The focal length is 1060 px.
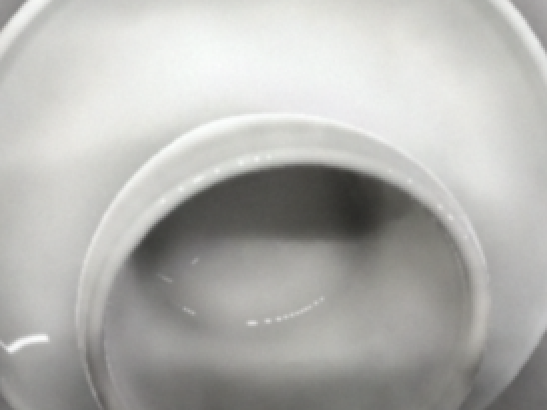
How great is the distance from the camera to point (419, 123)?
0.210 meters

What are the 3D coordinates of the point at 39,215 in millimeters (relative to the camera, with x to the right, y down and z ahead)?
(-46, 2, 203)

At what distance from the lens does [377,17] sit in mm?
199

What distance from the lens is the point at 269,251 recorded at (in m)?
0.211

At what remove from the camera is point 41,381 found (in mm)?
210

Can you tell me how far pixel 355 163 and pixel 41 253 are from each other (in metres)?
0.077

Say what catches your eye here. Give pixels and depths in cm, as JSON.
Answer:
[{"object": "small white cup", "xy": [301, 279], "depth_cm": 21.2}]

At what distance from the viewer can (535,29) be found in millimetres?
215

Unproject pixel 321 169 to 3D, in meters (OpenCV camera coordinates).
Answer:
(0.009, -0.007, 0.203)

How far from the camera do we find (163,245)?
20.4 centimetres

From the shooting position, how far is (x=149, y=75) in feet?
0.650

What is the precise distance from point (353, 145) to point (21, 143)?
0.069m

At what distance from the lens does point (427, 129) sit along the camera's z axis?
0.690 ft
